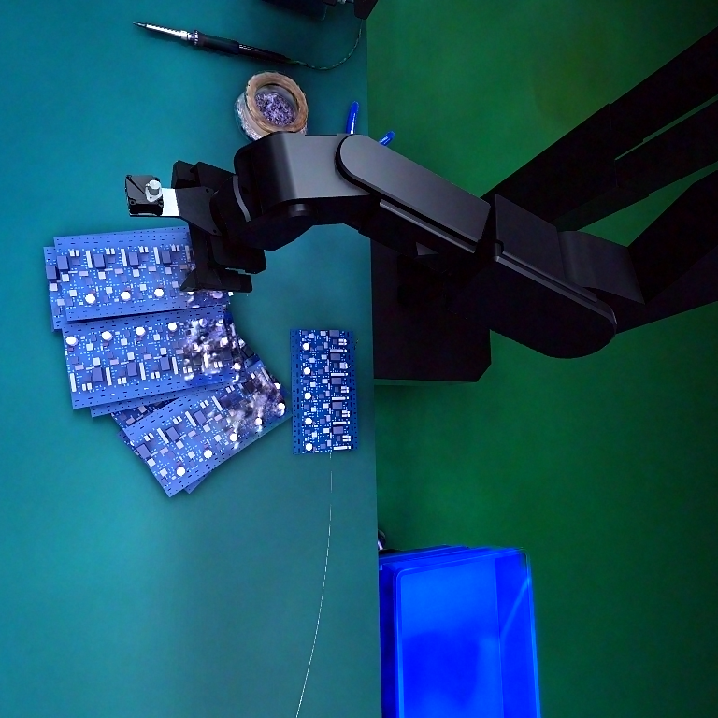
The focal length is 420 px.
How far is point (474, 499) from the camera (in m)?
1.581
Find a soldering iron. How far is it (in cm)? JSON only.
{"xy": [197, 39], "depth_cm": 62.9}
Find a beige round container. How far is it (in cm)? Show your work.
Pixel: (283, 83)
Edge pixels: (244, 105), (306, 98)
Span in pixels = √((306 - 244)² + (105 - 98)²) = 62 px
Actual span ≈ 9.9 cm
Distance from the camera = focal length · actual span / span in pixels = 420 · 9.9 / 62 = 67.1 cm
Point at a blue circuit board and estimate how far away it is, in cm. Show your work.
Pixel: (328, 386)
Edge pixels: (322, 330), (325, 452)
Span in pixels = √((325 - 322)² + (452 - 330)²) = 122 px
Actual span ≈ 18.8 cm
Distance from the camera = focal length · actual span / span in pixels = 420 · 18.8 / 122 = 64.7 cm
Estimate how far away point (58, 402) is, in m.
0.517
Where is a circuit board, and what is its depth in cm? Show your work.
Pixel: (129, 270)
Edge pixels: (137, 233), (146, 313)
Span in pixels = √((146 - 137)² + (313 - 233)²) = 81 px
Actual span ≈ 10.4 cm
Distance from the camera = focal length · actual span / span in pixels = 420 · 10.4 / 81 = 53.9 cm
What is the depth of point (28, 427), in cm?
50.2
